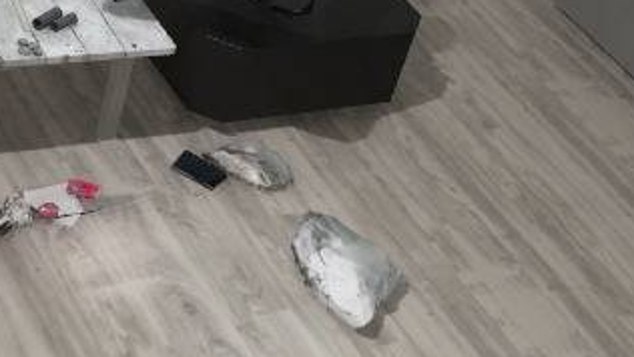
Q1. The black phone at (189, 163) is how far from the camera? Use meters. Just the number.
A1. 3.61

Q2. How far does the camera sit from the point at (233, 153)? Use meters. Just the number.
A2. 3.64

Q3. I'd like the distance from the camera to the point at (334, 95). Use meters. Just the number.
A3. 3.85

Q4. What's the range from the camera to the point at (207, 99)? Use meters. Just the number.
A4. 3.68

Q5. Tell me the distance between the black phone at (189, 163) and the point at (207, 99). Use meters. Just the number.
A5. 0.17

